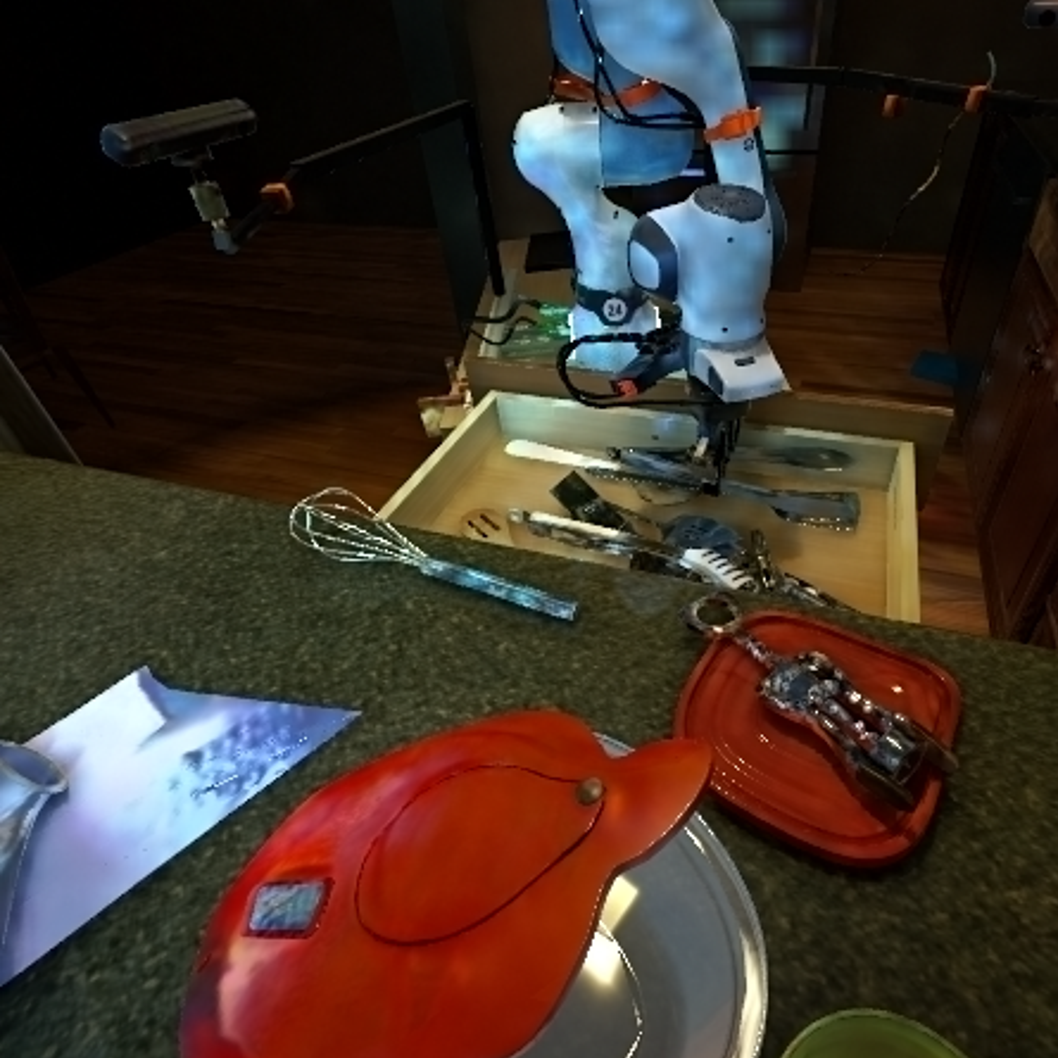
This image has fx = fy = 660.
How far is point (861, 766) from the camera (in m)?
0.36
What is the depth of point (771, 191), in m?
0.72
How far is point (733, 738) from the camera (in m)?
0.41
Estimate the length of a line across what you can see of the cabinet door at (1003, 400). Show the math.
Physical span ≈ 59.4 cm
Edges: (970, 502), (1043, 282)
Apparent span = sqrt((1043 - 970)^2 + (502 - 282)^2) = 232 px
